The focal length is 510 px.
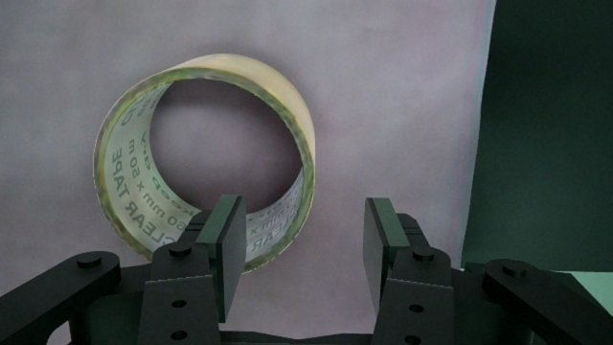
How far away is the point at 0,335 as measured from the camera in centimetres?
8.5

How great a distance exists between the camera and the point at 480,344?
0.110 m

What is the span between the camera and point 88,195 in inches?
10.57

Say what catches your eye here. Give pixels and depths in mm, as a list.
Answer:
- tape roll (132, 165): 234 mm

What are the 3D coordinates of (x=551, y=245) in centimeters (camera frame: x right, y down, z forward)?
(42.0, 12.6, 88.2)

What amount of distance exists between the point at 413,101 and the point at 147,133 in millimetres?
132

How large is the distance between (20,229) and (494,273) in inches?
10.03

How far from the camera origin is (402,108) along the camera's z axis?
0.826 feet

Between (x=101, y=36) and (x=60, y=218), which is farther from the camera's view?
(x=60, y=218)

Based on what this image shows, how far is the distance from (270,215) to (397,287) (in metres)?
0.164

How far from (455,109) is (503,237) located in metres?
0.695

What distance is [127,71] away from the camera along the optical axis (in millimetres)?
249

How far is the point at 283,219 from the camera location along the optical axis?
0.230 m

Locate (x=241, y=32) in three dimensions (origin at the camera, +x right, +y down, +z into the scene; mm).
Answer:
(-30, -66, 242)

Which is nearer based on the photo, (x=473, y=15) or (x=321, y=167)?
(x=473, y=15)

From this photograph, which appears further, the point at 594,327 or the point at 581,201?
the point at 581,201

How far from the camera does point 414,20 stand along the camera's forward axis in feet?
0.785

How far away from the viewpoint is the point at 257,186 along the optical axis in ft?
0.870
